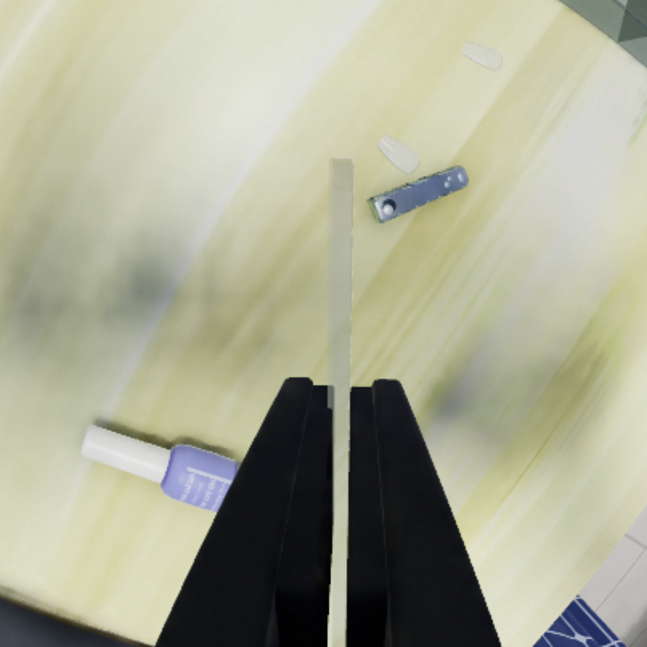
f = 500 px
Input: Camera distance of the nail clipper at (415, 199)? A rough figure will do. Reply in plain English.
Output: Maybe 24 centimeters.
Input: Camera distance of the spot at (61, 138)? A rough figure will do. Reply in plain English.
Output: Maybe 20 centimeters.
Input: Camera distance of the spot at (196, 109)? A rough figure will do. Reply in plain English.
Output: Maybe 22 centimeters.
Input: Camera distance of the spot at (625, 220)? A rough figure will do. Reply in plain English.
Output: Maybe 29 centimeters.
